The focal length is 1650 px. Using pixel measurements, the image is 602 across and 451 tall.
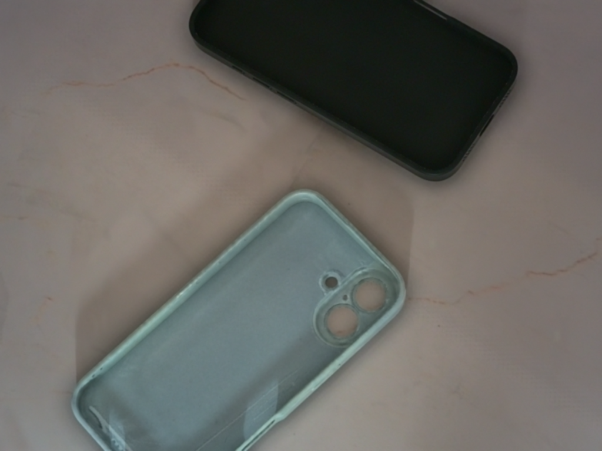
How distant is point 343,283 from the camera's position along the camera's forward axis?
754 millimetres

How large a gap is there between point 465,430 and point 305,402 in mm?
73

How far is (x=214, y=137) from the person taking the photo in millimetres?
786

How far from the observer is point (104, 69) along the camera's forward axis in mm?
802

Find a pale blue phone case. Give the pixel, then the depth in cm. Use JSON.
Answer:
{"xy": [278, 298], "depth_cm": 75.4}

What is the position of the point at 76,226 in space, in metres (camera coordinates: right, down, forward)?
(-0.106, 0.000, 0.778)

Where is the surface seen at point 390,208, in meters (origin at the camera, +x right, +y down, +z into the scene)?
(0.041, -0.008, 0.766)

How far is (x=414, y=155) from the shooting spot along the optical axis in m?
0.771

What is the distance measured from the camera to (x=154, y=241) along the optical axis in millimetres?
772

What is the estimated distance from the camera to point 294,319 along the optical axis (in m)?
0.750

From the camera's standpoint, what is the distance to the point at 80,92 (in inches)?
31.49

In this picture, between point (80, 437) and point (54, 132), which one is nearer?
point (80, 437)

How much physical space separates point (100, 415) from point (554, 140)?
24.4 centimetres

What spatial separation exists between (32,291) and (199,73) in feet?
0.432

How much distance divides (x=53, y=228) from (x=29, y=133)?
0.166 ft

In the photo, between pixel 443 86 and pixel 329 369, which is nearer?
pixel 329 369

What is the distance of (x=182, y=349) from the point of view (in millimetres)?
751

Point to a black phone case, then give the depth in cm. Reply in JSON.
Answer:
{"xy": [462, 77], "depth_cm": 78.1}
